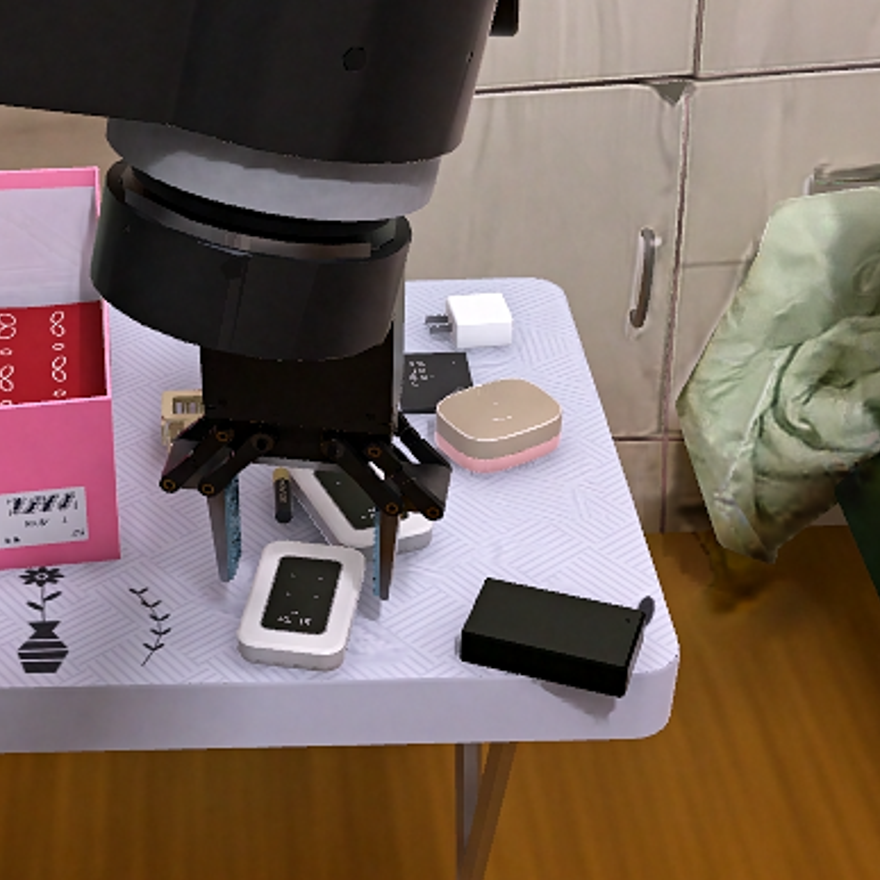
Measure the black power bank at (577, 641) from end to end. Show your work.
Real size: about 8.7 cm
Opposite edges: (468, 616), (638, 656)
Size in the image = sqrt((638 - 468)^2 + (656 - 616)^2) = 175 px
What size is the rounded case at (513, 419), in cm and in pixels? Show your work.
Real size: about 7.6 cm
Opposite edges: (436, 445), (559, 404)
Size in the image = sqrt((559 - 436)^2 + (445 - 404)^2) = 130 px
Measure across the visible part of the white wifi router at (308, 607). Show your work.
Real size: about 5.8 cm
Opposite edges: (250, 593), (354, 618)
Size in the image = sqrt((354 - 250)^2 + (618 - 593)^2) = 107 px
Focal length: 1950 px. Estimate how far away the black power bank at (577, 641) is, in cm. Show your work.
Depth = focal length * real size / size in the image = 1950 * 8.7 / 175 = 96.9 cm
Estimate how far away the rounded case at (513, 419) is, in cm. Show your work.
Depth = focal length * real size / size in the image = 1950 * 7.6 / 130 = 114.0 cm
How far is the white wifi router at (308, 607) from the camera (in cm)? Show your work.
Depth = focal length * real size / size in the image = 1950 * 5.8 / 107 = 105.7 cm
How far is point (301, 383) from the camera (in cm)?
92.4
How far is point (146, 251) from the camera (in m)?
0.439
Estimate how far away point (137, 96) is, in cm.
41.4
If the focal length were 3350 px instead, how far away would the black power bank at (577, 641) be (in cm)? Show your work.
Depth = focal length * real size / size in the image = 3350 * 8.7 / 175 = 166.5 cm
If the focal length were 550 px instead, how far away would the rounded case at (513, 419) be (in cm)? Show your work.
Depth = focal length * real size / size in the image = 550 * 7.6 / 130 = 32.2 cm
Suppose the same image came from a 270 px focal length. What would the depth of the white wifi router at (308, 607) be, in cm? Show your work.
Depth = focal length * real size / size in the image = 270 * 5.8 / 107 = 14.6 cm
